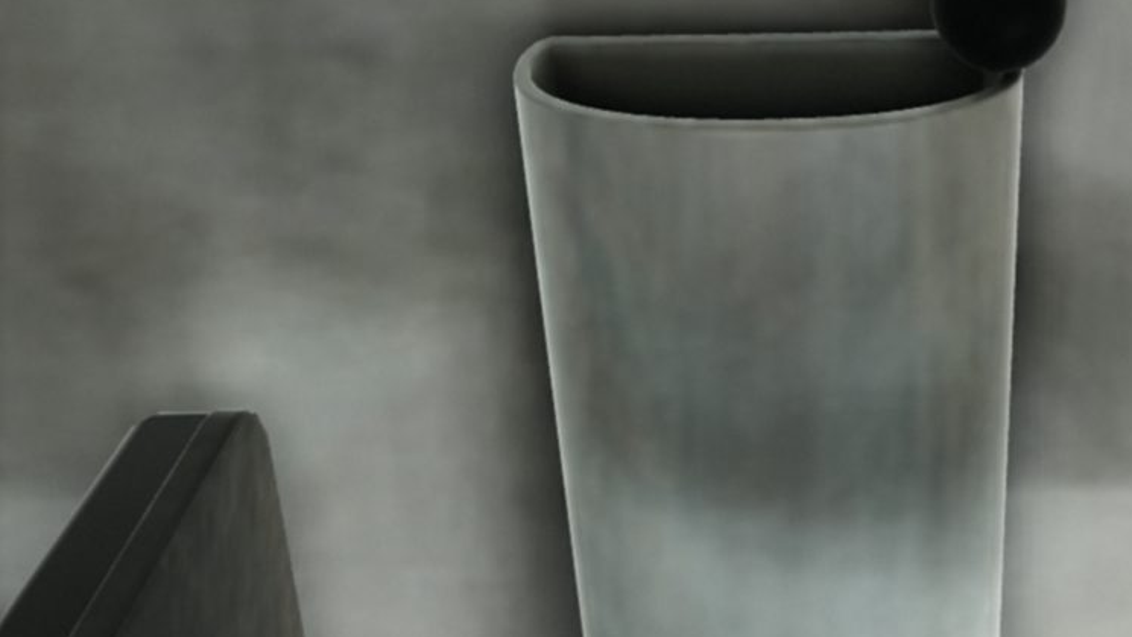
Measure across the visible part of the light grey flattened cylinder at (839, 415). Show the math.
Real size ≈ 2.6 cm
Edge pixels: (560, 450), (1008, 394)
Size in pixels = √((1008 - 560)² + (450 - 394)²) = 451 px
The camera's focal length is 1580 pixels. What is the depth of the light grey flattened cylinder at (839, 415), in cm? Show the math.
Distance = focal length · real size / size in pixels = 1580 · 2.6 / 451 = 9.1 cm
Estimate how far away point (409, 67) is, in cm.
9.2
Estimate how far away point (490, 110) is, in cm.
9.3
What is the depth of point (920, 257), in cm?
8.2
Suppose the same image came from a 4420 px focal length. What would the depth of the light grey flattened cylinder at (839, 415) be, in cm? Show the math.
Distance = focal length · real size / size in pixels = 4420 · 2.6 / 451 = 25.5 cm
